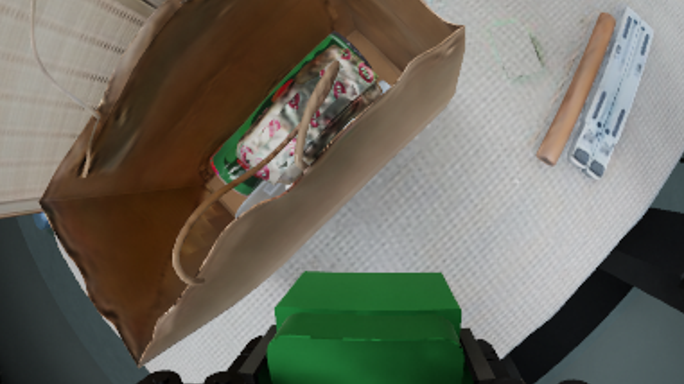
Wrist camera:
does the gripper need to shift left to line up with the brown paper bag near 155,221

Yes

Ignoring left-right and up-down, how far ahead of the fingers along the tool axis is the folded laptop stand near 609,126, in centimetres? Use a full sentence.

The folded laptop stand near 609,126 lies ahead of the gripper tips, along the gripper axis, by 25.7 cm.

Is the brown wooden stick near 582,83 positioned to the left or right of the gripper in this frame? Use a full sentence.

The brown wooden stick near 582,83 lies to the gripper's right.

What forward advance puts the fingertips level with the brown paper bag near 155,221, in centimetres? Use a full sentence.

Counting only the direction the gripper points, the brown paper bag near 155,221 is ahead of the jaw tips by 15.2 cm.

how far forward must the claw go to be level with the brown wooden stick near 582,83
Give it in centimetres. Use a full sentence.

The forward offset of the brown wooden stick near 582,83 from the gripper's fingertips along the gripper's axis is 24.7 cm.

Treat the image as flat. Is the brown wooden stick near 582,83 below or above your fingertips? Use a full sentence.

In the image, the brown wooden stick near 582,83 is above the fingertips.

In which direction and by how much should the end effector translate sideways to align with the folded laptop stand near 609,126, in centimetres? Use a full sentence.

The left/right gap between the gripper fingers and the folded laptop stand near 609,126 measures 30.3 cm right.

